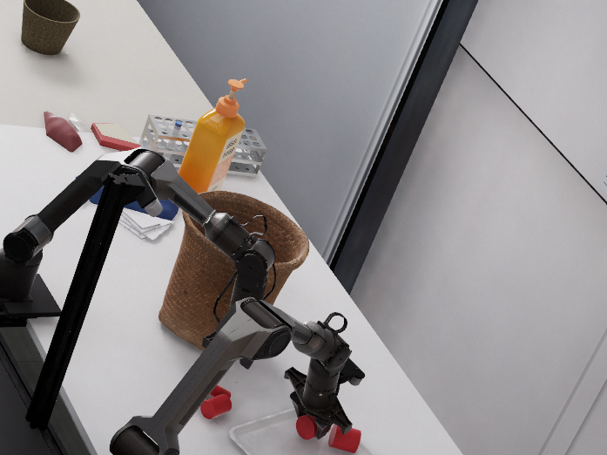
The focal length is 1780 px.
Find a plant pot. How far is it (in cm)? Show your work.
Pixel: (37, 24)
Endpoints: (21, 27), (74, 27)
Size in the image = 74 - 21 = 53 px
Real size ≈ 12.6 cm
Depth = focal length · real size / size in the image = 1780 · 12.6 / 53 = 423.2 cm
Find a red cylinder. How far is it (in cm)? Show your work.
Pixel: (213, 406)
Endpoints: (201, 412), (230, 400)
Size in the image = √((230 - 201)² + (412 - 400)²) = 31 px
Real size ≈ 5.9 cm
Depth = focal length · real size / size in the image = 1780 · 5.9 / 31 = 338.8 cm
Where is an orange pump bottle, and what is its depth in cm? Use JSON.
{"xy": [218, 138], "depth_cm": 379.8}
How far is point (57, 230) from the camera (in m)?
3.632
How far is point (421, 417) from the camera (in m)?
3.537
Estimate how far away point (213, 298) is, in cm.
337.7
